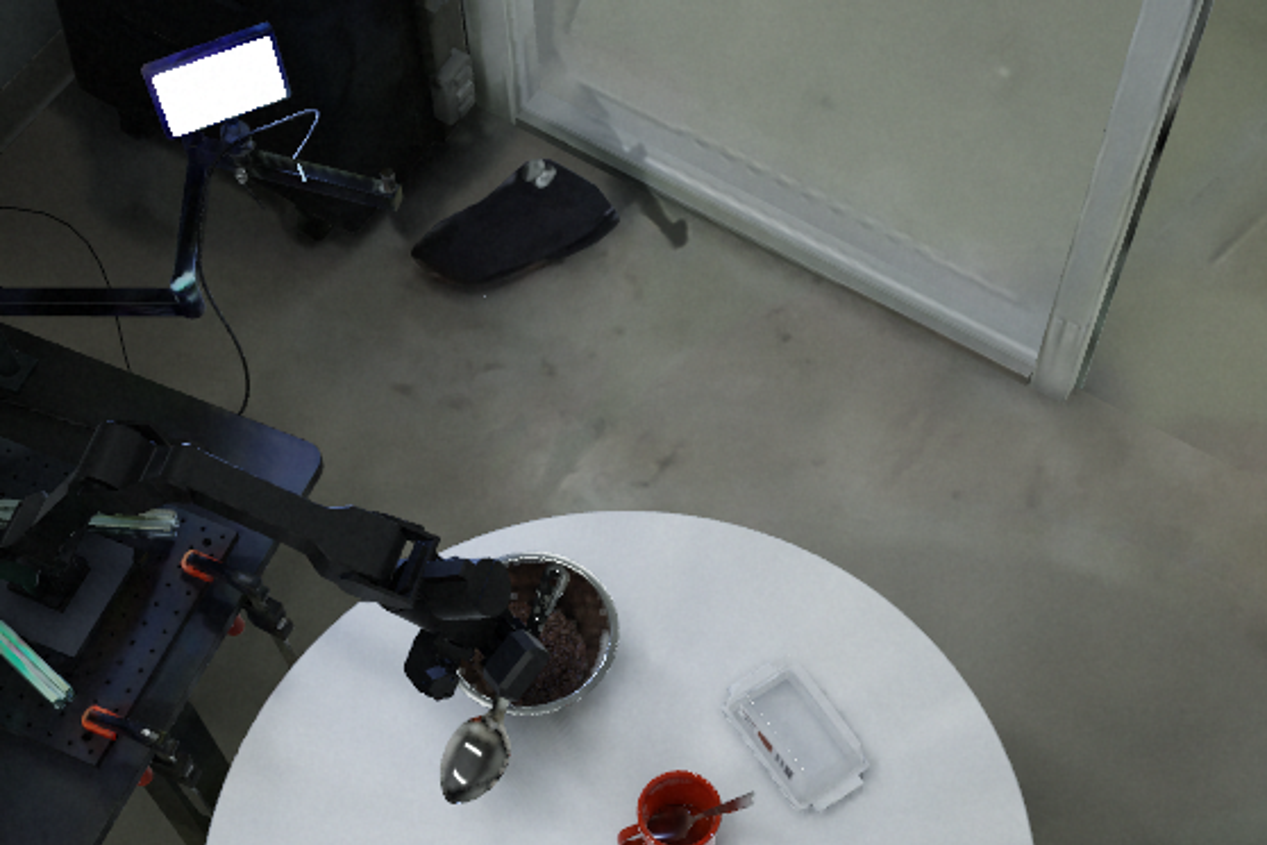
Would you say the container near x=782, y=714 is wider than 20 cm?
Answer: no
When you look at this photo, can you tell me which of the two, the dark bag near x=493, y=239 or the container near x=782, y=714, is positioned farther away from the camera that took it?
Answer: the dark bag
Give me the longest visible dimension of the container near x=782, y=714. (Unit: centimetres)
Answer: 16 cm
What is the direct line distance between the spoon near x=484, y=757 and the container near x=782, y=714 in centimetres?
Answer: 33 cm
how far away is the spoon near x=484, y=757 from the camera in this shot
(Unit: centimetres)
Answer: 212 cm
